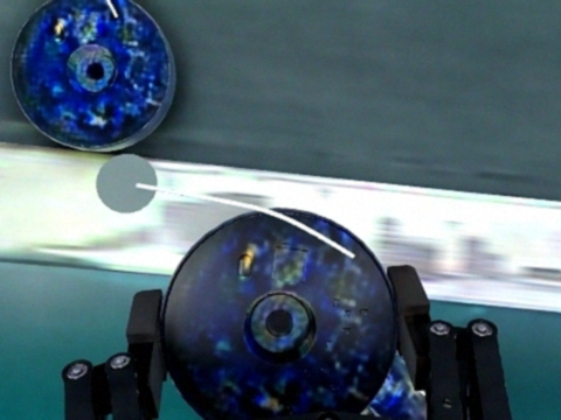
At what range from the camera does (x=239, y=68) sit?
0.875ft

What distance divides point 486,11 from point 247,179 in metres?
0.132

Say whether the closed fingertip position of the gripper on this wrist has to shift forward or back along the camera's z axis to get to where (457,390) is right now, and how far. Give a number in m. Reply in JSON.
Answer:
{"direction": "back", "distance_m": 0.040}

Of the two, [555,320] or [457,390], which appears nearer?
[457,390]

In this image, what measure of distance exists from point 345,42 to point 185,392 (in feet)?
0.564

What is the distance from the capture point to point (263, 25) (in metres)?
0.267

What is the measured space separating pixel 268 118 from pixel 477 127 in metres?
0.094

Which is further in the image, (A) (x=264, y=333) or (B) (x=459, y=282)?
(B) (x=459, y=282)

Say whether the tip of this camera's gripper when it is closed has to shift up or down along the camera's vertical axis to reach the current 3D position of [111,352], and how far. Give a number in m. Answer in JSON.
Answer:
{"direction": "down", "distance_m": 0.033}

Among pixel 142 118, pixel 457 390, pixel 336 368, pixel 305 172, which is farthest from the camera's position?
pixel 305 172

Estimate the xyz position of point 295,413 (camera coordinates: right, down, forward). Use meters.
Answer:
(0.004, 0.056, 0.164)

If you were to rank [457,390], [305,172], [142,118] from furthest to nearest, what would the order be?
[305,172] → [142,118] → [457,390]

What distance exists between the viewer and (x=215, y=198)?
15.5cm

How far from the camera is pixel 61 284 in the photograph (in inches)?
10.06

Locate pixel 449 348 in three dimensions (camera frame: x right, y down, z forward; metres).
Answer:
(0.041, 0.033, 0.144)

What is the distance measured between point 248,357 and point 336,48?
15.7 cm

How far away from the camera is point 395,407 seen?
0.720 ft

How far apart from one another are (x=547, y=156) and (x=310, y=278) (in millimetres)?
162

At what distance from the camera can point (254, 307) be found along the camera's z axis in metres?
0.169

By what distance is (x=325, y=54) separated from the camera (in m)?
0.267

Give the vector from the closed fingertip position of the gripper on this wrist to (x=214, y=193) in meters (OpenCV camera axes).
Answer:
(-0.027, -0.036, 0.081)

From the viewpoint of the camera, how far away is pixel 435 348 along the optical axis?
14.5cm

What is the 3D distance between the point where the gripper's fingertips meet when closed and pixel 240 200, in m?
0.089

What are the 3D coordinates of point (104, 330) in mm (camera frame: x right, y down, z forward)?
(-75, 52, 256)

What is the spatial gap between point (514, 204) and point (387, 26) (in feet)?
0.318

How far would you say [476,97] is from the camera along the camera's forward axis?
0.269 m

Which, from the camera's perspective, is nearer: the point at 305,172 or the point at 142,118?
the point at 142,118
